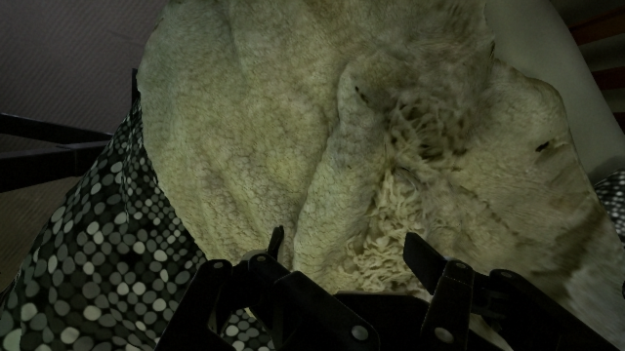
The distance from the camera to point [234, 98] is 295 millimetres.
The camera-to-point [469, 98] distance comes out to 230 millimetres.
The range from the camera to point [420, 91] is 229 millimetres.
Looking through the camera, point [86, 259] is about 379 millimetres away.
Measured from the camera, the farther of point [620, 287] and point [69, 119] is point [69, 119].
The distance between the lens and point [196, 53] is 307 millimetres.
